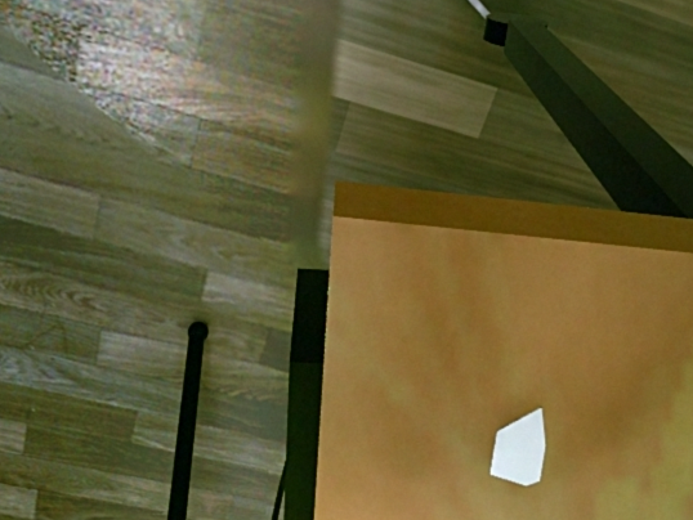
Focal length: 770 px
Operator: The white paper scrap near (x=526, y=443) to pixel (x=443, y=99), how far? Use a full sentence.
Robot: The actual distance between the white paper scrap near (x=526, y=443) and pixel (x=443, y=99) is close to 31.3 inches.
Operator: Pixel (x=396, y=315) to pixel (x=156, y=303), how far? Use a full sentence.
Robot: The actual distance between pixel (x=396, y=315) and pixel (x=156, y=303) is close to 37.2 inches.
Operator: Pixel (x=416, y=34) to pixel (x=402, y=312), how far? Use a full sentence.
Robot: The actual distance between pixel (x=416, y=34) and pixel (x=402, y=312) is close to 30.9 inches.
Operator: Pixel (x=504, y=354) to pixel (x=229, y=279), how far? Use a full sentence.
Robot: The actual distance between pixel (x=504, y=354) and pixel (x=229, y=279) is close to 35.6 inches.
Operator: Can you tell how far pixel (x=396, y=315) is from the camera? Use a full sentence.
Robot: Measured from the camera, pixel (x=396, y=315) is 6.6 inches away.
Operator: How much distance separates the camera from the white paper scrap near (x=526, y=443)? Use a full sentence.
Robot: The camera sees the white paper scrap near (x=526, y=443) at a depth of 7.2 inches.
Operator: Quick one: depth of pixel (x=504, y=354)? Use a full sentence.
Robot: The camera is separated from pixel (x=504, y=354) by 6.8 inches.
